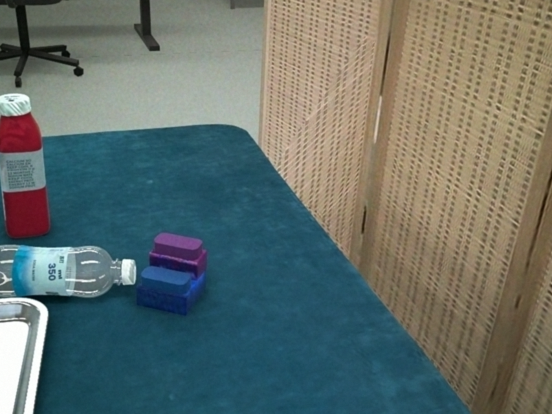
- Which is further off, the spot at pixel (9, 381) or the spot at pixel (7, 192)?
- The spot at pixel (7, 192)
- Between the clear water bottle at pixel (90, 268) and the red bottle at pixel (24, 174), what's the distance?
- ~7.4 in
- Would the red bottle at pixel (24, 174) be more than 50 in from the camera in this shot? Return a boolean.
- False
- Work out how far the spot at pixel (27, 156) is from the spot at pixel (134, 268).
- ~8.2 in
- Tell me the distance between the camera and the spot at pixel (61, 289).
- ~30.7 in
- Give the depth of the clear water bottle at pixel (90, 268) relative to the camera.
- ~30.4 in
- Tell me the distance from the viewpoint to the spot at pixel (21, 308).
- ~30.0 in
